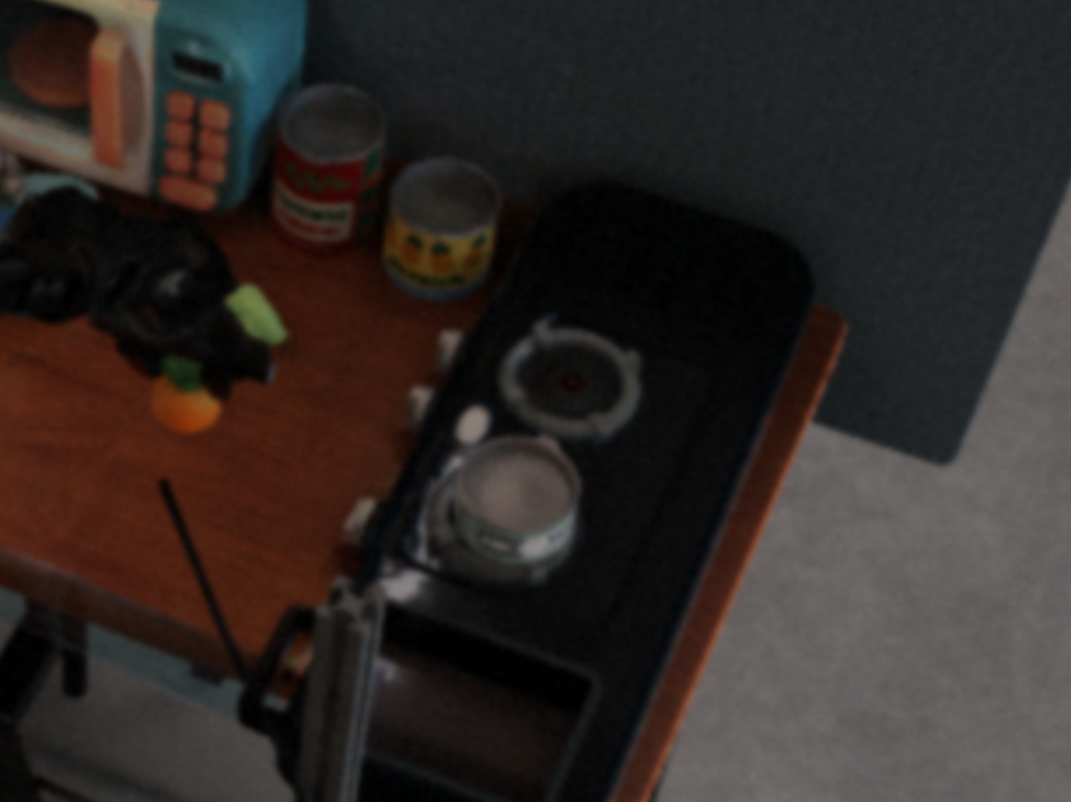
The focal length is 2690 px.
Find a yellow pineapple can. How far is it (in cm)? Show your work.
Position in the image: (421, 225)
Endpoints: (433, 300), (449, 158)
Size in pixels = √((449 − 433)² + (300 − 158)²) = 143 px
Physical size ≈ 8.7 cm
Depth = focal length × physical size / size in pixels = 2690 × 8.7 / 143 = 163.7 cm
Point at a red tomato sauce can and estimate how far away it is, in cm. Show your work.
Position in the image: (330, 145)
Endpoints: (321, 255), (334, 84)
Size in pixels = √((334 − 321)² + (255 − 84)²) = 171 px
Physical size ≈ 10.3 cm
Depth = focal length × physical size / size in pixels = 2690 × 10.3 / 171 = 162.0 cm
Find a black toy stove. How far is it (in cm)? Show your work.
Position in the image: (533, 719)
Endpoints: (406, 458), (703, 580)
Size in pixels = √((703 − 406)² + (580 − 458)²) = 321 px
Physical size ≈ 17.9 cm
Depth = focal length × physical size / size in pixels = 2690 × 17.9 / 321 = 150.0 cm
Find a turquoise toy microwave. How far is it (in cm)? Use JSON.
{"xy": [176, 71], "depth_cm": 159.6}
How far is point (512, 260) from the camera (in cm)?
162.3
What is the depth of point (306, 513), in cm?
155.4
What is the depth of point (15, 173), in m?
1.688
